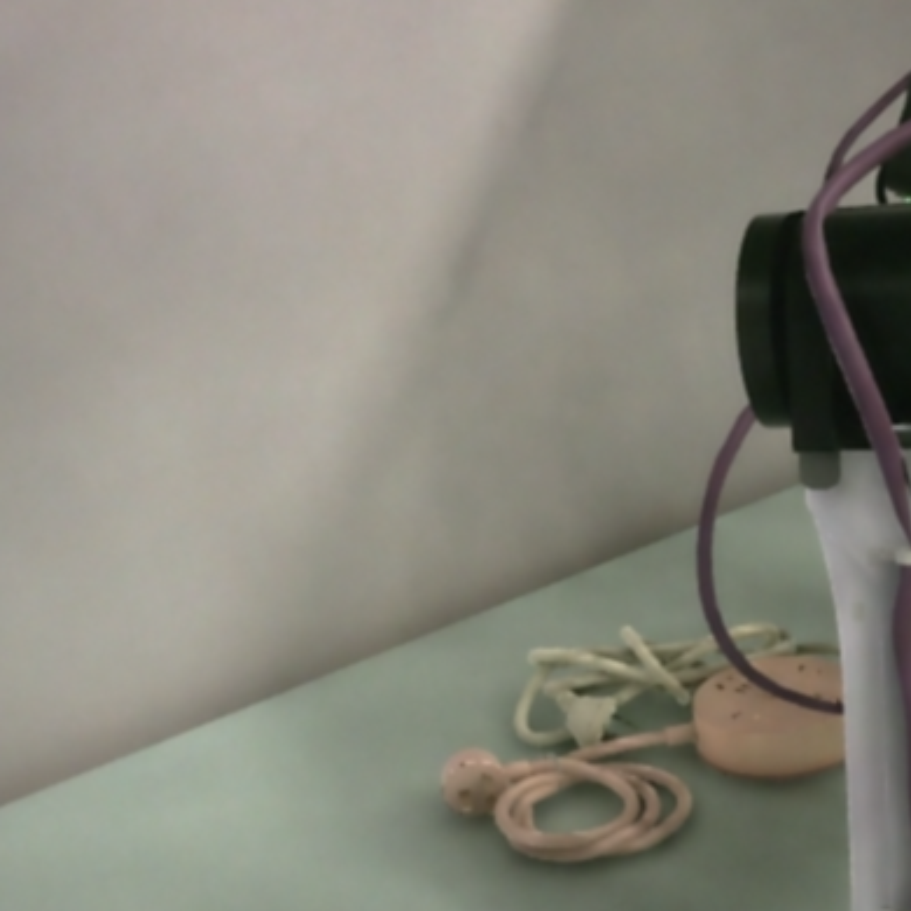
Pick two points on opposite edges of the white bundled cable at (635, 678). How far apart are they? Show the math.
Real size ≈ 12.5 cm
Edges: (516, 709), (706, 661)
Apparent size = √((706 - 516)² + (709 - 661)²) = 196 px
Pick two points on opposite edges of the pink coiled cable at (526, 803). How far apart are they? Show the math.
Real size ≈ 14.0 cm
Edges: (442, 792), (681, 823)
Apparent size = √((681 - 442)² + (823 - 792)²) = 241 px
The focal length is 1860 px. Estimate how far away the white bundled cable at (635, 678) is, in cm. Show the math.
Distance from the camera = focal length × real size / apparent size = 1860 × 12.5 / 196 = 118.6 cm
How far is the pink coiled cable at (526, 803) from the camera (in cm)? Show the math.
Distance from the camera = focal length × real size / apparent size = 1860 × 14.0 / 241 = 108.0 cm
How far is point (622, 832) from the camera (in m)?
0.994
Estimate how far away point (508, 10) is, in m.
1.295
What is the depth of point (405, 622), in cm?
133.8
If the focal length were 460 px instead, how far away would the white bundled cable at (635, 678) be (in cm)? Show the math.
Distance from the camera = focal length × real size / apparent size = 460 × 12.5 / 196 = 29.3 cm
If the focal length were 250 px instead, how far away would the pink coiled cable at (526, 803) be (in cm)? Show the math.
Distance from the camera = focal length × real size / apparent size = 250 × 14.0 / 241 = 14.5 cm
